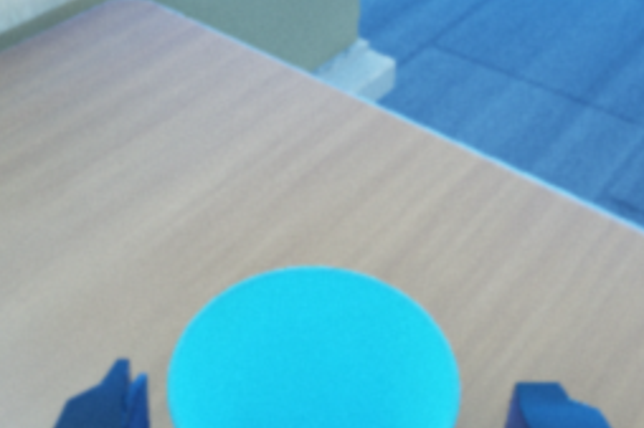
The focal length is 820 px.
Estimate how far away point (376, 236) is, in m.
0.221
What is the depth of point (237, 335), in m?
0.139
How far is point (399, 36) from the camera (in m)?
1.810
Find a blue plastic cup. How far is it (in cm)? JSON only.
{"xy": [308, 421], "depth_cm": 15.8}
